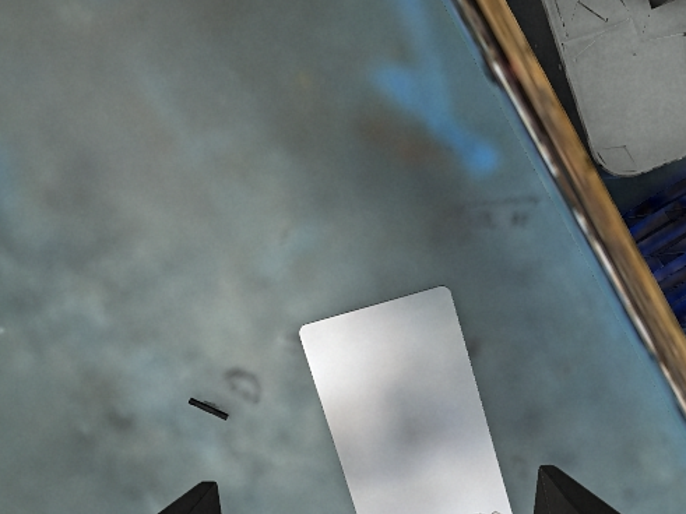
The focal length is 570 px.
From the look of it, the flat rectangular sheet seen at (397, 393) is 18.5 centimetres from the camera.
The range from the camera to point (654, 407) is 18.0 centimetres.
The distance of the flat rectangular sheet seen at (397, 393) from point (514, 70) is about 10.9 centimetres.
Point (451, 182) sits 17.8 centimetres from the camera.
Seen from the camera, point (375, 239) lies at a depth of 18.2 centimetres.
Point (281, 400) appears at a camera distance of 19.0 centimetres.
The vector from point (654, 407) to point (281, 400) has a length of 12.5 centimetres.
Measured point to point, point (451, 182) and point (375, 239) are 3.0 centimetres apart.
